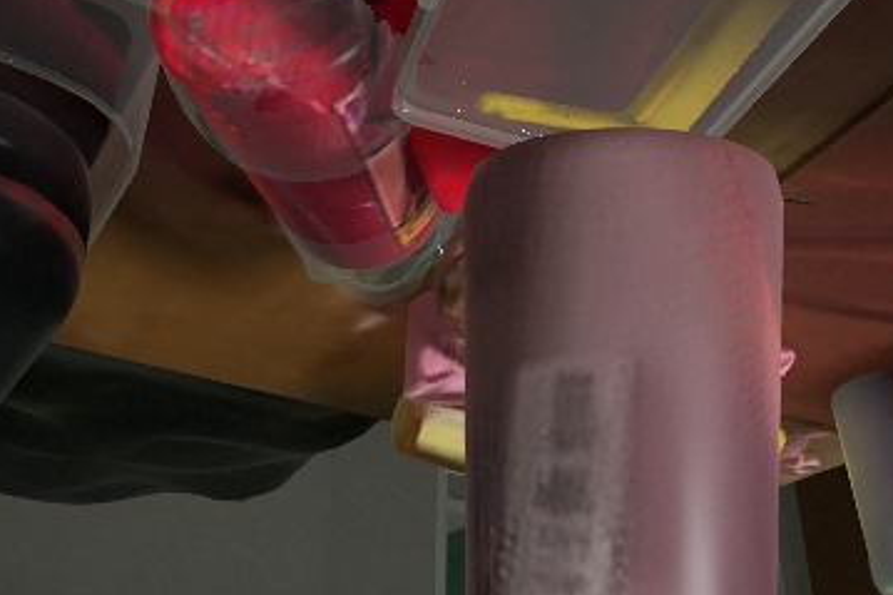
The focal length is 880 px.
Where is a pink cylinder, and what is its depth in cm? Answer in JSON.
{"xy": [593, 543], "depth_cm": 12.3}
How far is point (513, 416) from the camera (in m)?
0.130
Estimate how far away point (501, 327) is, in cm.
13.3
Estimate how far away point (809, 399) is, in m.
0.486
